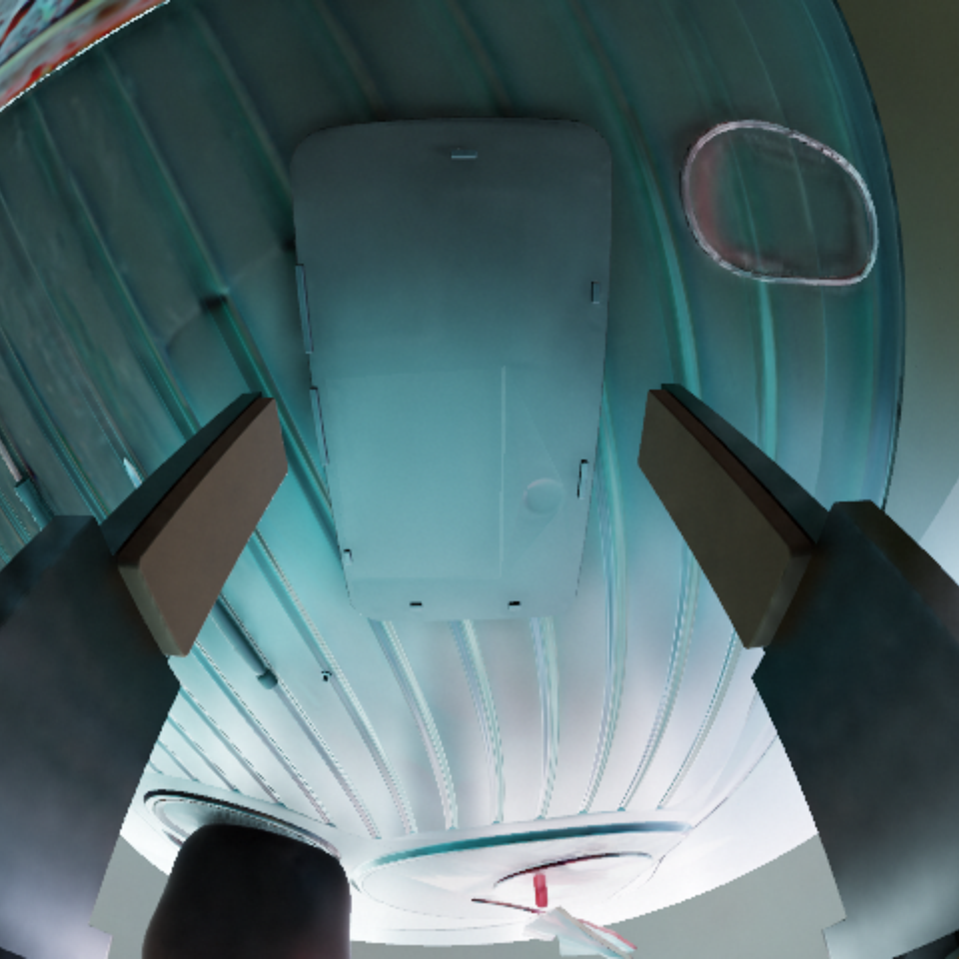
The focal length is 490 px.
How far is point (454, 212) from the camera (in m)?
0.08
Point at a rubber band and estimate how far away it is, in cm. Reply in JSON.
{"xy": [822, 148], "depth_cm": 6.2}
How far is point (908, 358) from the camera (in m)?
0.09
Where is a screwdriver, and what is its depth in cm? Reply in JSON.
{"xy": [236, 640], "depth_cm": 12.5}
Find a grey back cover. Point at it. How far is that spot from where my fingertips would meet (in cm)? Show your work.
Where the fingertips would meet: pixel (462, 428), depth ≈ 8.5 cm
Grey back cover: pixel (414, 300), depth ≈ 8.5 cm
Forward = object depth - fingertip depth = 8.5 - 8.5 = 0.0 cm
Right of the fingertips ≈ -0.8 cm
Down from the fingertips ≈ -2.3 cm
Total distance = √(forward² + right² + down²) = √(0.0² + (-0.8)² + (-2.3)²) = 2.4 cm
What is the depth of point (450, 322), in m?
0.09
